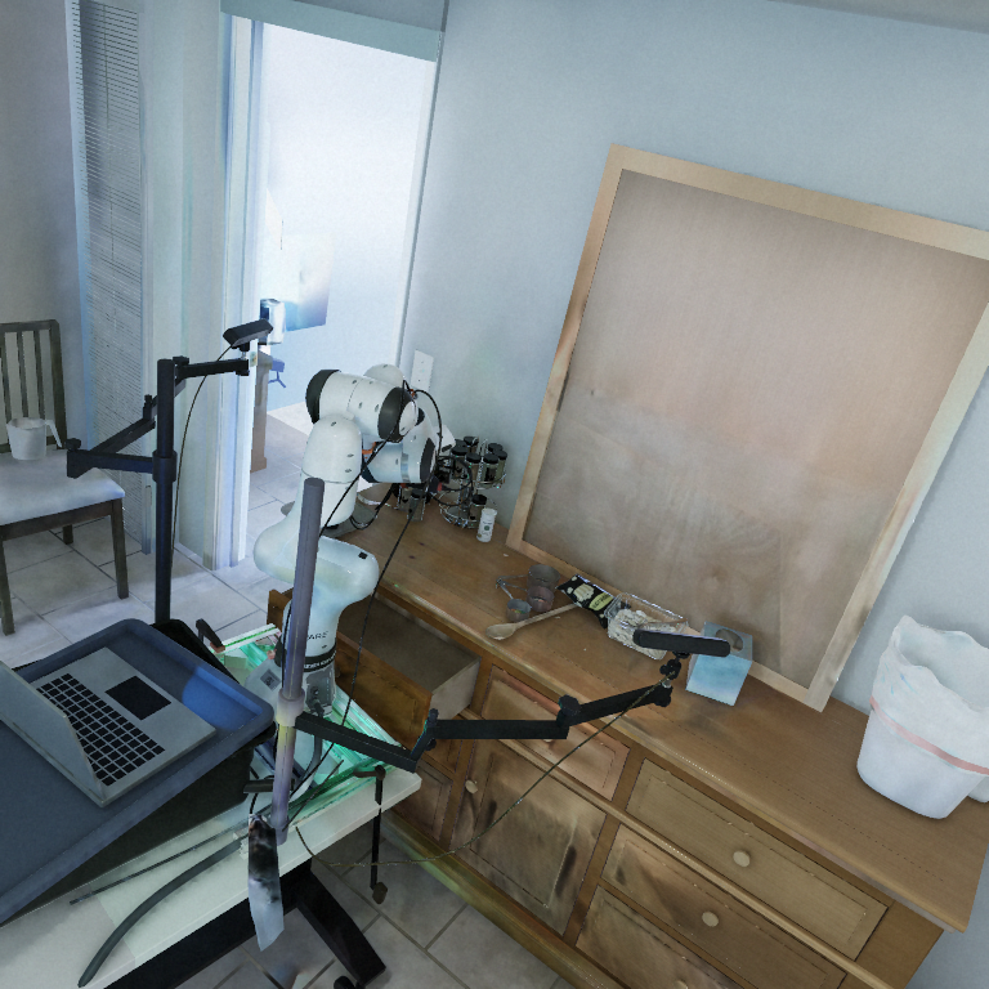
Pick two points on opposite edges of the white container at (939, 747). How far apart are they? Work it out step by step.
Real span ≈ 37.7 cm
Opposite edges: (914, 811), (949, 631)
Span in the image = √((949 − 914)² + (811 − 631)²) = 183 px
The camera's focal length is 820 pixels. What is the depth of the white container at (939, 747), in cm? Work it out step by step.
Distance = focal length × real span ÷ span in the image = 820 × 37.7 ÷ 183 = 168.9 cm
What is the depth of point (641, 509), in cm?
207.3
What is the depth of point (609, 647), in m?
2.00
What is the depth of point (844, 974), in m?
1.69
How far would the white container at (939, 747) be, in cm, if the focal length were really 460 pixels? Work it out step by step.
Distance = focal length × real span ÷ span in the image = 460 × 37.7 ÷ 183 = 94.8 cm
